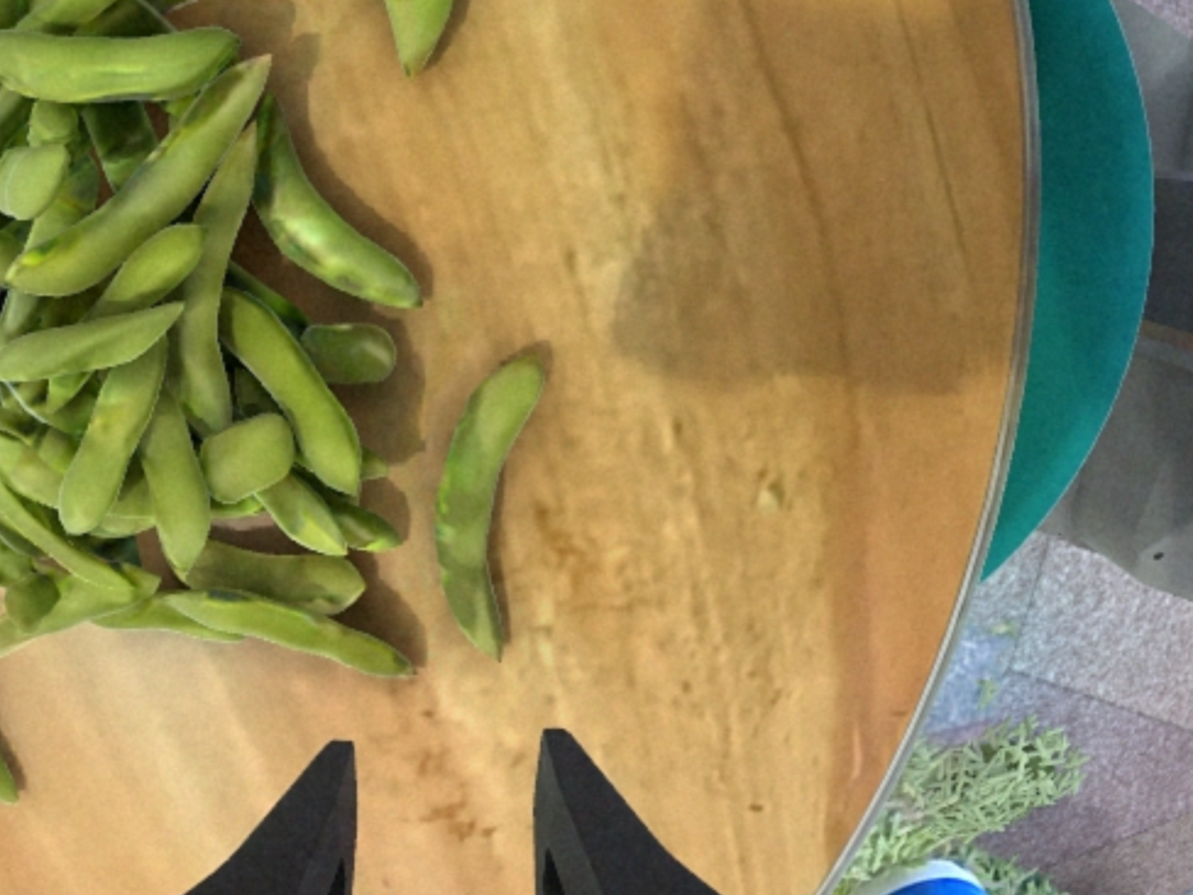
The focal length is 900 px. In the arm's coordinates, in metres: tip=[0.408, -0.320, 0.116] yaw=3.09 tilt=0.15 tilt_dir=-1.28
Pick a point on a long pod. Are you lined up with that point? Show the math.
Long pod: at (147, 191)
Going straight down, the gripper lands at: (473, 525)
Error right in the image: about -0.062 m
Error up in the image: about 0.071 m
Image right, in the arm's axes = (cos(yaw), sin(yaw)) = (cos(3.09), sin(3.09)) = (-0.999, 0.052)
Image up, in the arm's axes = (-sin(yaw), cos(yaw)) = (-0.052, -0.999)
Move = error right * image right + error up * image up = -0.062 * (-0.999, 0.052) + 0.071 * (-0.052, -0.999) = (0.058, -0.074) m
Target = tip + move = (0.408, -0.320) + (0.058, -0.074) = (0.466, -0.394) m
Length of the move = sqrt(0.058^2 + (-0.074)^2) = 0.094 m
Lined up (within 0.02 m)? 0.094 >= 0.02, so no
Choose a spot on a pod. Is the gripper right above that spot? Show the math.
Pod: at (128, 397)
Going straight down, the gripper lands at: (473, 525)
Error right in the image: about -0.064 m
Error up in the image: about 0.033 m
Image right, in the arm's axes = (cos(yaw), sin(yaw)) = (cos(3.09), sin(3.09)) = (-0.999, 0.052)
Image up, in the arm's axes = (-sin(yaw), cos(yaw)) = (-0.052, -0.999)
Move = error right * image right + error up * image up = -0.064 * (-0.999, 0.052) + 0.033 * (-0.052, -0.999) = (0.062, -0.036) m
Target = tip + move = (0.408, -0.320) + (0.062, -0.036) = (0.470, -0.356) m
Length of the move = sqrt(0.062^2 + (-0.036)^2) = 0.072 m
Lined up (within 0.02 m)? 0.072 >= 0.02, so no
